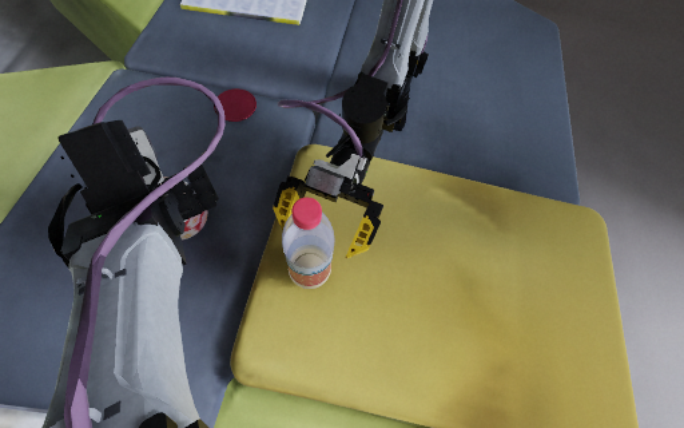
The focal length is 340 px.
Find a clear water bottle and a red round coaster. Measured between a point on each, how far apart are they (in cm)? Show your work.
Clear water bottle: pixel (317, 262), depth ≈ 41.6 cm
Red round coaster: pixel (241, 104), depth ≈ 73.8 cm
Offset in the image plane ≈ 35.1 cm
Depth offset = 73.8 - 41.6 = 32.2 cm
Distance = √(offset in the image plane² + depth offset²) = √(35.1² + 32.2²) = 47.6 cm
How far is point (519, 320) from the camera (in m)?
0.545
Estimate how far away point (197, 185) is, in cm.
47.0
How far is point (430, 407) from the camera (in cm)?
48.5
